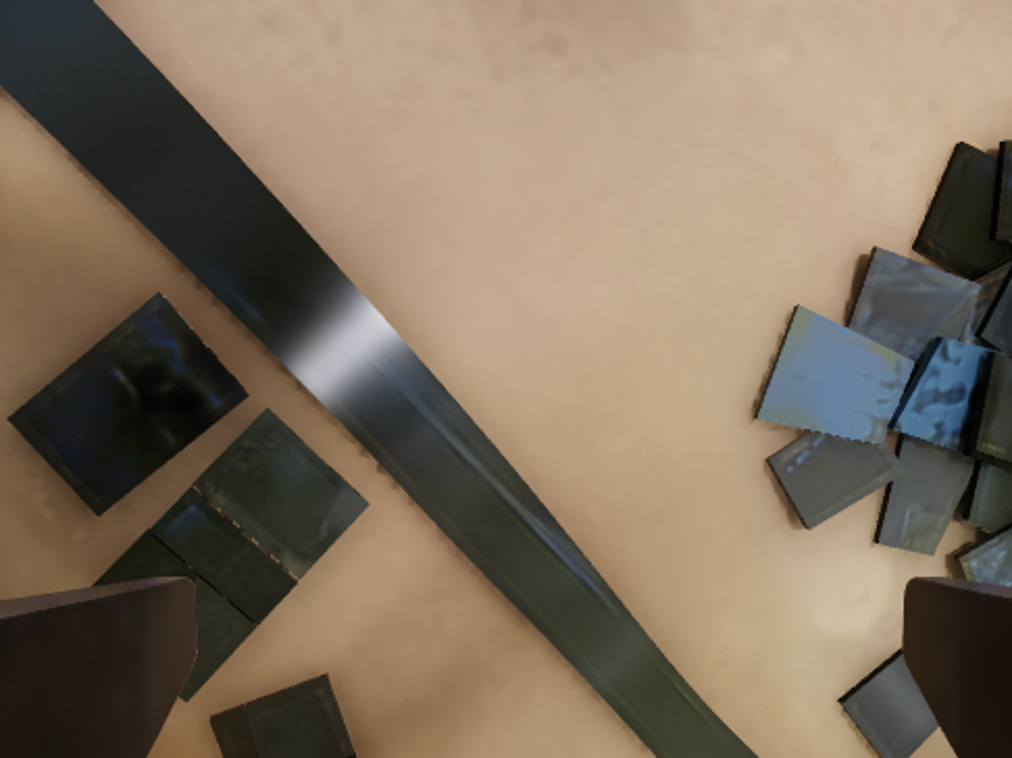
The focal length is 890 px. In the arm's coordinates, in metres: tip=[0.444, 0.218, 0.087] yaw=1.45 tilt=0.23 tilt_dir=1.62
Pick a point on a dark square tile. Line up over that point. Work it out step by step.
Dark square tile: at (271, 469)
Going straight down, the gripper lands at: (456, 511)
Offset right in the image: about -0.038 m
Offset up in the image: about 0.011 m
Image right, in the arm's axes = (cos(yaw), sin(yaw)) = (cos(1.45), sin(1.45)) = (0.121, 0.993)
Image up, in the arm's axes = (-sin(yaw), cos(yaw)) = (-0.993, 0.121)
Move = offset right * image right + offset up * image up = -0.038 * (0.121, 0.993) + 0.011 * (-0.993, 0.121) = (-0.016, -0.036) m
New position = tip + move = (0.444, 0.218) + (-0.016, -0.036) = (0.428, 0.182) m
Length of the move = sqrt((-0.016)^2 + (-0.036)^2) = 0.039 m
Lined up to begin with (within 0.02 m)? 0.039 >= 0.02, so no
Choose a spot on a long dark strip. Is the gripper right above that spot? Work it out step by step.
Long dark strip: at (342, 327)
Going straight down, the gripper lands at: (456, 511)
Offset right in the image: about -0.023 m
Offset up in the image: about 0.039 m
Image right, in the arm's axes = (cos(yaw), sin(yaw)) = (cos(1.45), sin(1.45)) = (0.121, 0.993)
Image up, in the arm's axes = (-sin(yaw), cos(yaw)) = (-0.993, 0.121)
Move = offset right * image right + offset up * image up = -0.023 * (0.121, 0.993) + 0.039 * (-0.993, 0.121) = (-0.042, -0.018) m
New position = tip + move = (0.444, 0.218) + (-0.042, -0.018) = (0.402, 0.200) m
Length of the move = sqrt((-0.042)^2 + (-0.018)^2) = 0.046 m
Lined up (within 0.02 m)? 0.046 >= 0.02, so no
